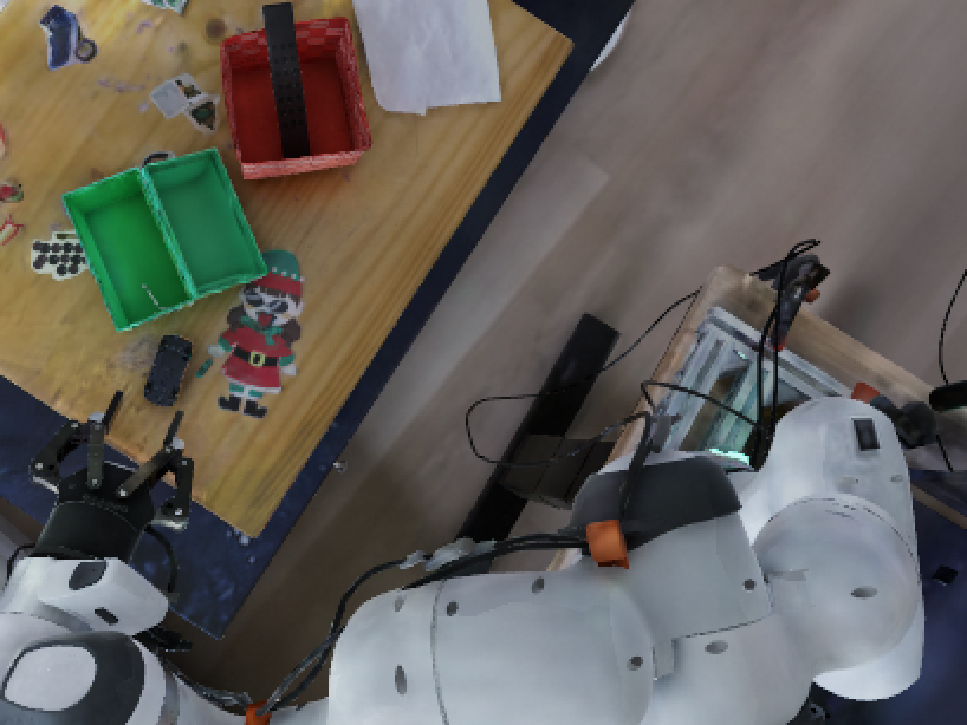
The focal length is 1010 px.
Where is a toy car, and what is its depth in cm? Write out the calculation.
Pixel: (169, 381)
Opposite edges: (156, 406), (180, 335)
Span in pixels = √((180 − 156)² + (406 − 335)²) = 75 px
Physical span ≈ 7.1 cm
Depth = focal length × physical span / span in pixels = 1010 × 7.1 / 75 = 95.6 cm
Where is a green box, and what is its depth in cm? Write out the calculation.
Pixel: (202, 242)
Opposite edges: (87, 265), (239, 205)
Span in pixels = √((239 − 87)² + (265 − 205)²) = 163 px
Physical span ≈ 15.5 cm
Depth = focal length × physical span / span in pixels = 1010 × 15.5 / 163 = 96.0 cm
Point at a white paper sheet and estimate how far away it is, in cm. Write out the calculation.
Pixel: (448, 53)
Opposite edges: (366, 49), (491, 28)
Span in pixels = √((491 − 366)² + (49 − 28)²) = 127 px
Physical span ≈ 13.3 cm
Depth = focal length × physical span / span in pixels = 1010 × 13.3 / 127 = 105.8 cm
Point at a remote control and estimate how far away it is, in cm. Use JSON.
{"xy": [296, 140], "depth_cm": 99.3}
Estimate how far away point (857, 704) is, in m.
1.197
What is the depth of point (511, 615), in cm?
57.0
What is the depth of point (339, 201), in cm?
101.6
